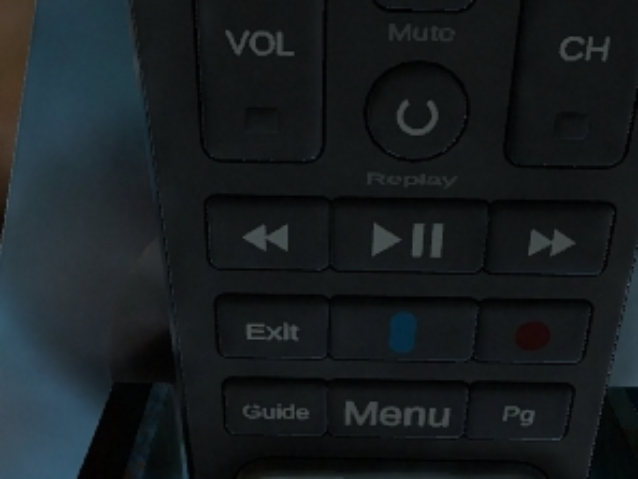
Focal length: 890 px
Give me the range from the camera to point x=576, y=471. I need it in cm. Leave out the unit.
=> 9.2
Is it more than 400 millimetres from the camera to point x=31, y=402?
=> no
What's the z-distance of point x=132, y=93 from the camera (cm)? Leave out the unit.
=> 13.0
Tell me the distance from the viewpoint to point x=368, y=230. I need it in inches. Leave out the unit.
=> 3.1
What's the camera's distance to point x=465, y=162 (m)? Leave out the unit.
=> 0.076
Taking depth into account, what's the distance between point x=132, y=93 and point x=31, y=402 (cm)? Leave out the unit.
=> 6.1
